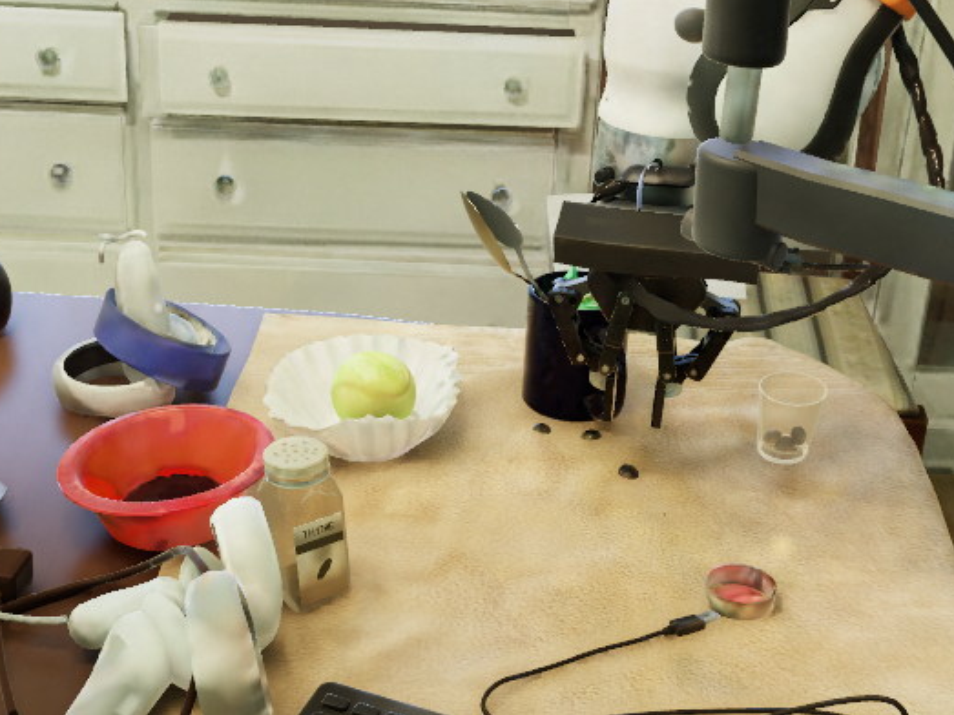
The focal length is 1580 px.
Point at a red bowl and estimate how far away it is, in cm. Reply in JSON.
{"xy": [179, 486], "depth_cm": 109.6}
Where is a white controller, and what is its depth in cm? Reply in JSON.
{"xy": [114, 684], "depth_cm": 84.7}
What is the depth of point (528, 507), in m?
1.11
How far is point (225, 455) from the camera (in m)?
1.10
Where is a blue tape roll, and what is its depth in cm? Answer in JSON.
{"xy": [177, 373], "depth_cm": 118.8}
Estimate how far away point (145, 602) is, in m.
0.89
